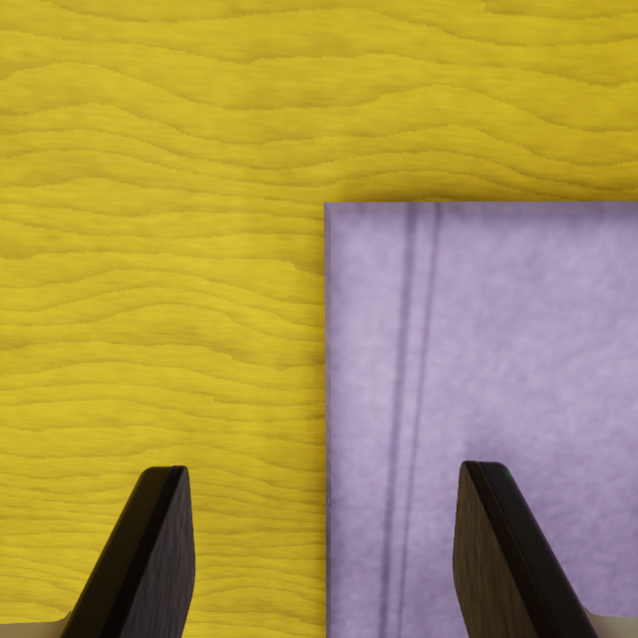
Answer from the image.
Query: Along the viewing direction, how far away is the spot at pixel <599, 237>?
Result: 10.5 cm
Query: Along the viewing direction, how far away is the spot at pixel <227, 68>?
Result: 10.7 cm
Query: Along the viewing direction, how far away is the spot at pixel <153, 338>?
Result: 13.0 cm
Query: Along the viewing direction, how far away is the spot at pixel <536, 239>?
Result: 10.6 cm
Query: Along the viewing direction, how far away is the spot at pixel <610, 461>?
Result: 13.4 cm
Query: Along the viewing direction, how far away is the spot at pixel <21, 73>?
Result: 10.8 cm
